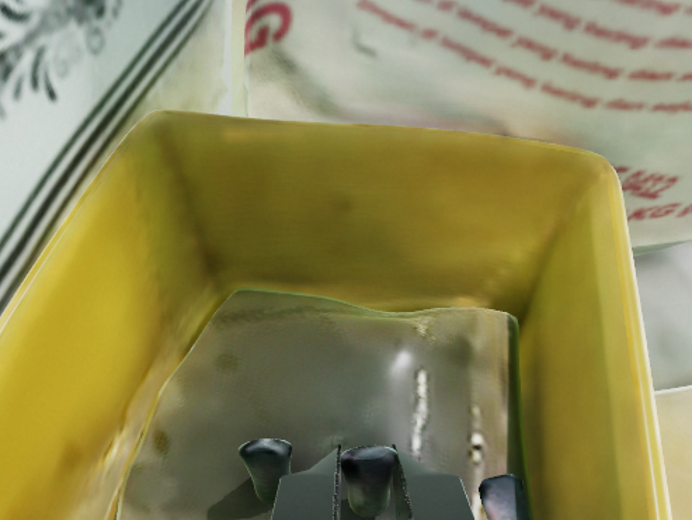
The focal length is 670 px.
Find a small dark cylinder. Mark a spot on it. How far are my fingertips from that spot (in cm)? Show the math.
Where the fingertips would meet: at (366, 451), depth ≈ 17.1 cm
Small dark cylinder: at (361, 478), depth ≈ 15.8 cm
Ahead = object depth - fingertip depth = 15.8 - 17.1 = -1.3 cm
Right of the fingertips ≈ -0.1 cm
Down from the fingertips ≈ 0.3 cm
Straight-line distance = √(ahead² + right² + down²) = √((-1.3)² + (-0.1)² + 0.3²) = 1.3 cm
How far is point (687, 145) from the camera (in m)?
0.213
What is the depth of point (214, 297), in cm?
27.1
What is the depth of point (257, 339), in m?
0.225
